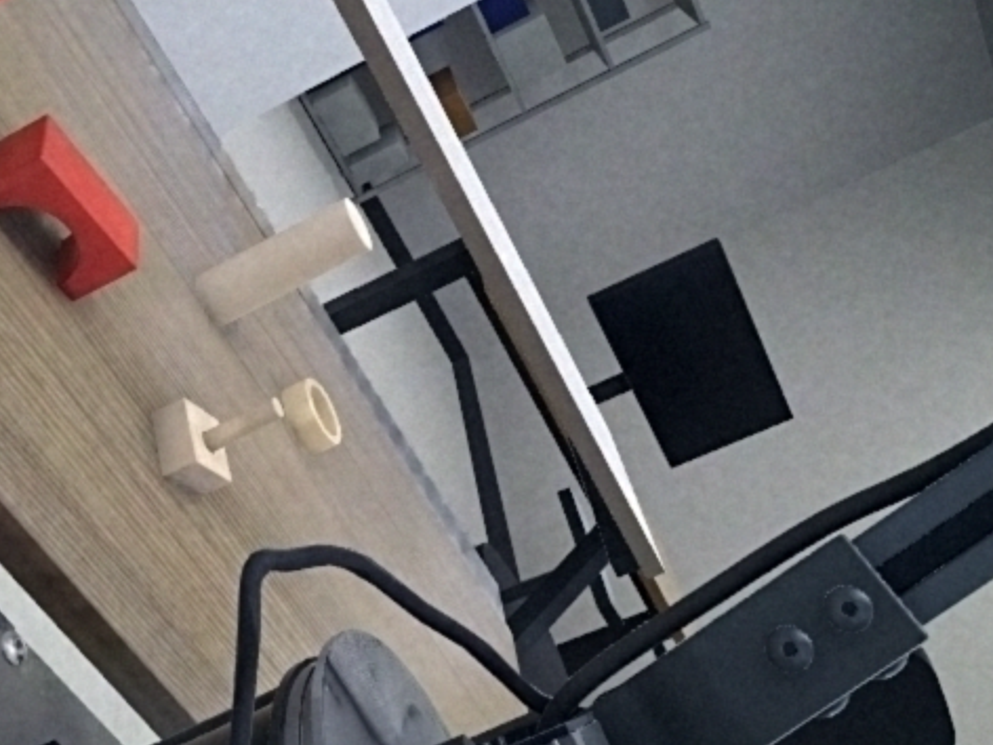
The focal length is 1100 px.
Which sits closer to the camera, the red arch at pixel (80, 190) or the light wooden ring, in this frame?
The red arch is closer.
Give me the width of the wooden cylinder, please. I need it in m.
Around 0.029 meters, I'd say.
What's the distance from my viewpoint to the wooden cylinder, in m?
0.558 meters from the camera.
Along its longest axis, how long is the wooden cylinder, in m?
Looks like 0.093 meters.
